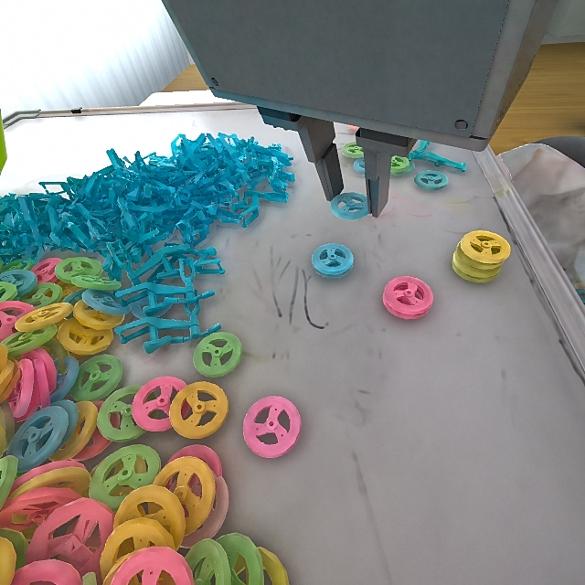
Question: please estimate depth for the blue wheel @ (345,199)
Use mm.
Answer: 226

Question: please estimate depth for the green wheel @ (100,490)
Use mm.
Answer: 137

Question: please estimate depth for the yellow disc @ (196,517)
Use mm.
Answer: 130

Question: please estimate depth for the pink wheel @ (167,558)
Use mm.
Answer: 109

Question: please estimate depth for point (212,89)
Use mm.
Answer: 173

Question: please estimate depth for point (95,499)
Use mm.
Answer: 133

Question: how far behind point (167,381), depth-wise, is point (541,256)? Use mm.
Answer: 43

